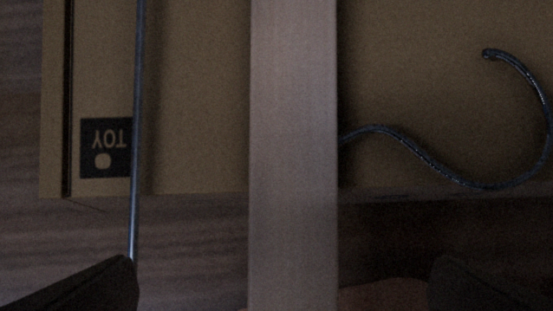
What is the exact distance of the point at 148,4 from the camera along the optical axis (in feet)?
0.700

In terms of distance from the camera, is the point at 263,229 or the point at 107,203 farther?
the point at 107,203

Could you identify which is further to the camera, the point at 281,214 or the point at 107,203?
the point at 107,203

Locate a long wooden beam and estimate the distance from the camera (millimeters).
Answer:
[294, 148], 193 millimeters

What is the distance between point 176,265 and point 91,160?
7.4 centimetres

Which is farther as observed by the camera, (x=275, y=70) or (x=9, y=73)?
(x=9, y=73)

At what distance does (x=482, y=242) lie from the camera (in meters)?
0.266

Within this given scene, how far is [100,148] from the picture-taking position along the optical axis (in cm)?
20.5

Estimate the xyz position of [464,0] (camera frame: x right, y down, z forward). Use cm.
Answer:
(6.5, -5.4, 21.7)

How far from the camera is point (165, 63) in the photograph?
210 mm

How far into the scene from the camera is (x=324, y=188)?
192 mm

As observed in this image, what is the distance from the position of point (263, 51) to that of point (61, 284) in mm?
123

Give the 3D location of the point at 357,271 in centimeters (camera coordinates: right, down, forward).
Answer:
(3.4, 4.9, 26.2)

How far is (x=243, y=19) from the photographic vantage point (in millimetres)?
213

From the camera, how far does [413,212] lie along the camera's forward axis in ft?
0.877

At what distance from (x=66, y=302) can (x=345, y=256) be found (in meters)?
0.192

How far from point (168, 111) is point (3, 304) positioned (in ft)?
0.385

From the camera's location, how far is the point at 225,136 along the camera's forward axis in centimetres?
20.7
